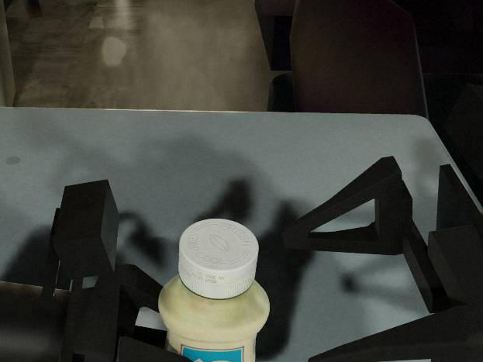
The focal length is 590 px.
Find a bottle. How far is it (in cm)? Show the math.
Location: (240, 319)
Edges: (166, 337), (255, 347)
Apparent span = √((255 - 166)² + (347 - 337)²) = 90 px
Actual span ≈ 5.0 cm
Distance = focal length · actual span / apparent span = 590 · 5.0 / 90 = 32.8 cm
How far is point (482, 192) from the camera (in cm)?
151.9
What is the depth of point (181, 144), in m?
0.821
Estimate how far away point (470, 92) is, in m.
0.271
